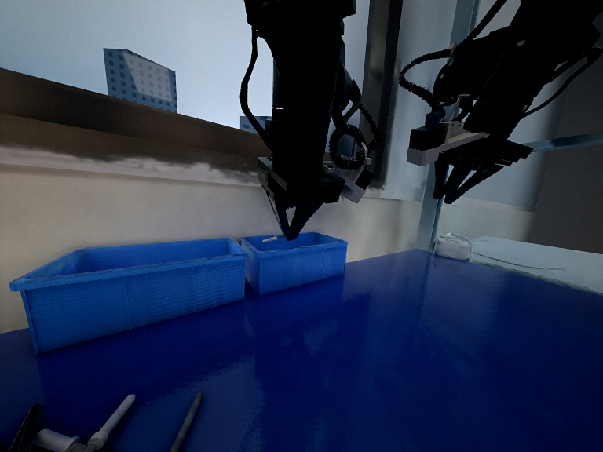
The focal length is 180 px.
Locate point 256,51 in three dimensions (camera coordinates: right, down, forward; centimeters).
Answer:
(-3.0, -11.8, 11.9)

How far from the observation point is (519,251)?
0.546 metres

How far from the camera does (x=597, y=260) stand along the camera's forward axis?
1.607 feet

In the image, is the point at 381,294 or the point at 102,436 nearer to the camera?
the point at 102,436

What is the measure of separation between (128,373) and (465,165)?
0.414 metres

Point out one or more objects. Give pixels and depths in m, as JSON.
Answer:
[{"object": "black rod", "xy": [27, 440], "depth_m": 0.073}, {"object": "blue bin", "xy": [151, 292], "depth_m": 0.146}]

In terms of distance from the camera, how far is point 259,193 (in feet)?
0.862

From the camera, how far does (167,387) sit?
0.339 feet

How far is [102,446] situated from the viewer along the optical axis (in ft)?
0.257

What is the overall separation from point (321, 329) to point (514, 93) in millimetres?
361

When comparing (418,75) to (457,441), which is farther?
(418,75)

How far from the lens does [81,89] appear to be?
18.6 cm

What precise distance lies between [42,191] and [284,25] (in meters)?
0.245

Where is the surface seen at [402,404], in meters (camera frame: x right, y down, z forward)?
(0.058, 0.103, 0.102)

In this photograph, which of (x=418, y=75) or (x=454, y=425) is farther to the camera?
(x=418, y=75)

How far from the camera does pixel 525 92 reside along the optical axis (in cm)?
21.6

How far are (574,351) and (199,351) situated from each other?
0.996 ft

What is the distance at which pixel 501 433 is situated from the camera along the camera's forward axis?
0.091 m
